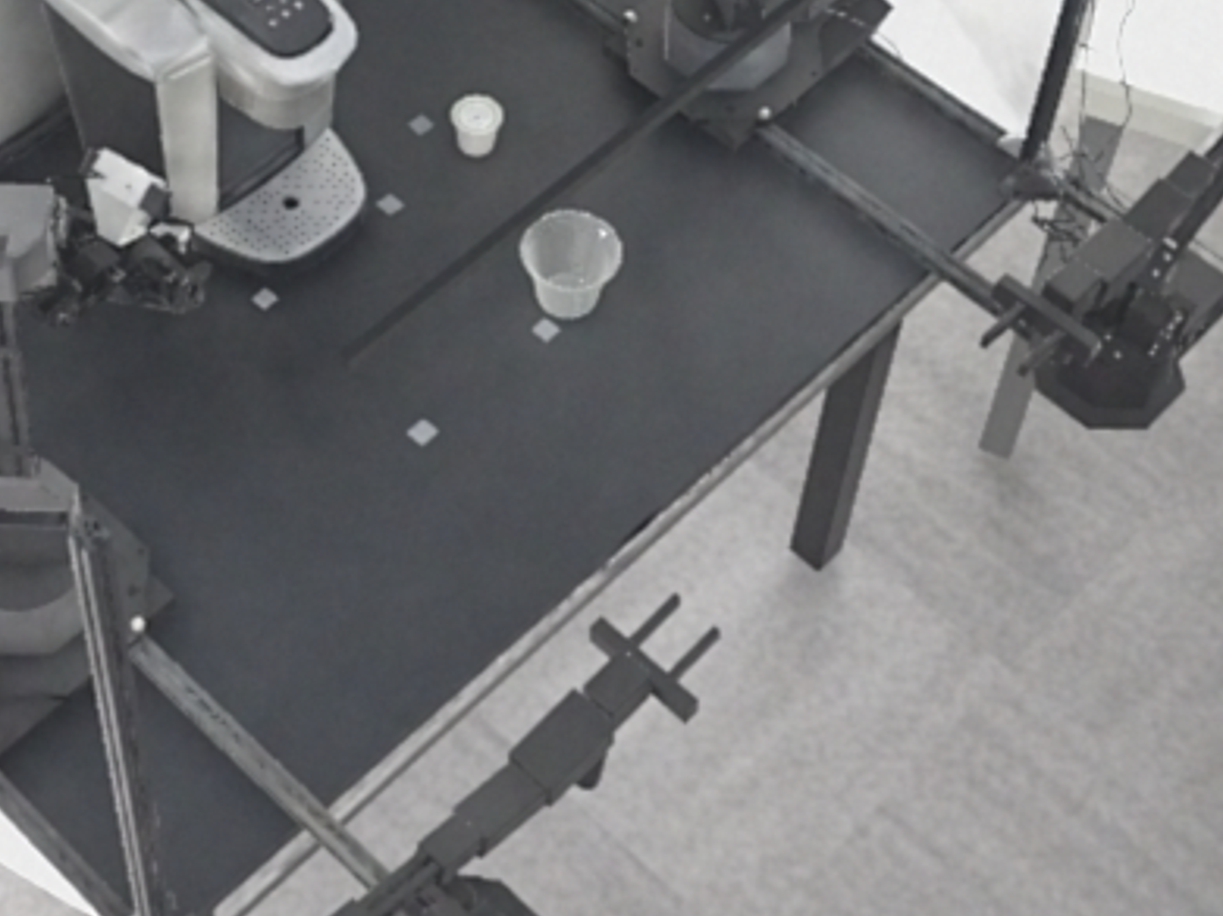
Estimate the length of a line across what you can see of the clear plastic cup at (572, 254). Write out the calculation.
Actual size ~ 9.5 cm
Edges: (536, 291), (605, 222)
Size in pixels = sqrt((605 - 536)**2 + (291 - 222)**2) = 98 px
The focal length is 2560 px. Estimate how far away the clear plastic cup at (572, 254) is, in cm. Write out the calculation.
Depth = focal length * actual size / size in pixels = 2560 * 9.5 / 98 = 248.2 cm
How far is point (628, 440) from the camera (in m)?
2.40
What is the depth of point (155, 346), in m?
2.46
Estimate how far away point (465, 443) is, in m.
2.40
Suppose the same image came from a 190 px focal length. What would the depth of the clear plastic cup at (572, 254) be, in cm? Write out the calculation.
Depth = focal length * actual size / size in pixels = 190 * 9.5 / 98 = 18.4 cm
